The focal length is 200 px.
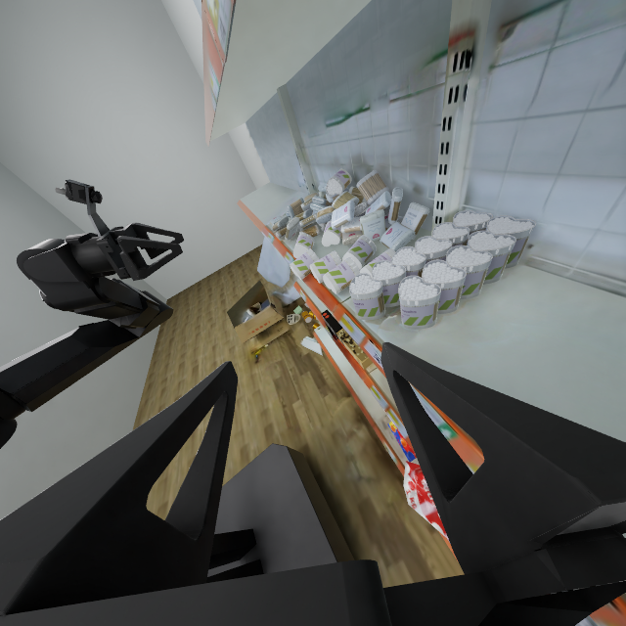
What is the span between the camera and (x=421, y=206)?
0.476 metres

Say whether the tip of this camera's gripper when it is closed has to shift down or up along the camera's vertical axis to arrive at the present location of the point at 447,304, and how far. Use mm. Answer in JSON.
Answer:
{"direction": "up", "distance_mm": 40}

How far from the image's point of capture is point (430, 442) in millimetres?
82

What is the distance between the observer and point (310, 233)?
2.369 feet

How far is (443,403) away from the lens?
0.065 metres

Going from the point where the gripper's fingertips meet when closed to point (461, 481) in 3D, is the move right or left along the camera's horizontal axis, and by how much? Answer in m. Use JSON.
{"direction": "right", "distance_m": 0.057}

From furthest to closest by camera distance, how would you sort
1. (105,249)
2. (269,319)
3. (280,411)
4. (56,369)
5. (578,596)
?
(269,319) → (280,411) → (56,369) → (105,249) → (578,596)

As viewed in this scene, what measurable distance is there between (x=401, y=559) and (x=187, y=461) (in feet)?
4.530

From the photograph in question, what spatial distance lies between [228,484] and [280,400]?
0.549m

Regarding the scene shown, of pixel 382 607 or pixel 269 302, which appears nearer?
pixel 382 607

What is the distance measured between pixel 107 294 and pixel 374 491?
1.275 metres

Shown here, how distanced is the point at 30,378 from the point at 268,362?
1409 mm

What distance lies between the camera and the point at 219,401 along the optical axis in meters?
0.095

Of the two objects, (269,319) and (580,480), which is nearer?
(580,480)

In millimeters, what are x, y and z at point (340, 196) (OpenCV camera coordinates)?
(91, -383, 656)

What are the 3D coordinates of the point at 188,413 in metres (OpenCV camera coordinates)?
(-0.042, 0.033, 0.067)

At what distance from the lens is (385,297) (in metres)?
0.388

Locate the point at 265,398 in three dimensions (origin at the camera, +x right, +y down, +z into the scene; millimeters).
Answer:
(-359, 648, 1517)

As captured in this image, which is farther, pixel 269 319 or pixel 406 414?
pixel 269 319

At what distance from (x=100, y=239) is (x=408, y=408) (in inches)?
17.75

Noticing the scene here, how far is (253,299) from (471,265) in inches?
62.71

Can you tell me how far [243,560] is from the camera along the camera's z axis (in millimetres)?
788

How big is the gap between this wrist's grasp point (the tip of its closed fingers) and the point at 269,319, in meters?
1.507

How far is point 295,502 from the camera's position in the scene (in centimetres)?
84.9

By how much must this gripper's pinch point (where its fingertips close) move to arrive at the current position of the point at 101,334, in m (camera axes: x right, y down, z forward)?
(-0.519, 0.026, 0.384)

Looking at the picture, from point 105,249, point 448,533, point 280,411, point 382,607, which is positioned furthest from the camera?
point 280,411

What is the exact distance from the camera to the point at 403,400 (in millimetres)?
92
